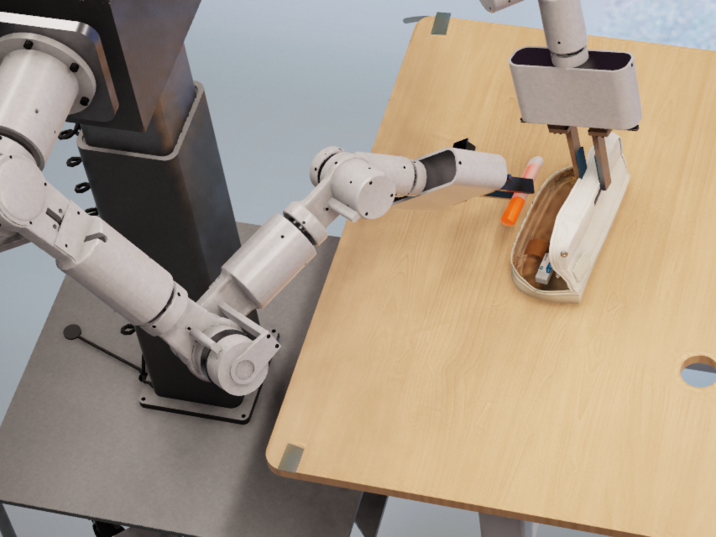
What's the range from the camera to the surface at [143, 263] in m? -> 2.47 meters.
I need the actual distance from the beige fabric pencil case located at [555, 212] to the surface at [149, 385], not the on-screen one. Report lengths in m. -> 0.73 meters.
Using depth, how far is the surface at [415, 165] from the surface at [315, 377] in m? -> 0.31 meters.
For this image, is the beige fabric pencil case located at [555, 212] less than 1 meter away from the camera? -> No.
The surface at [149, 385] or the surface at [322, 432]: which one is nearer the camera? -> The surface at [322, 432].
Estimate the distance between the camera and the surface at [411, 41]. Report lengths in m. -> 3.18 meters.
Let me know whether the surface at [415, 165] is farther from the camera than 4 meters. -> No.
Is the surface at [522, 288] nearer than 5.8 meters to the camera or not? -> Yes.
